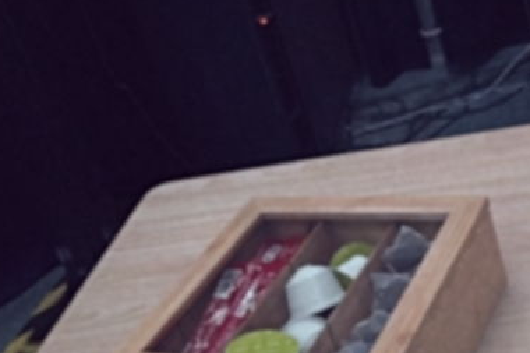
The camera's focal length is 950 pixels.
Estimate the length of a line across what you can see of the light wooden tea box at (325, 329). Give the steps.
Actual size ≈ 25.0 cm
Opposite edges: (156, 304), (476, 352)
Size in the image = √((476 − 156)² + (352 − 304)²) = 324 px
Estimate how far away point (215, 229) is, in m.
1.010
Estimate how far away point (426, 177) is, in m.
0.998
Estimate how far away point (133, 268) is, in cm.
97.8
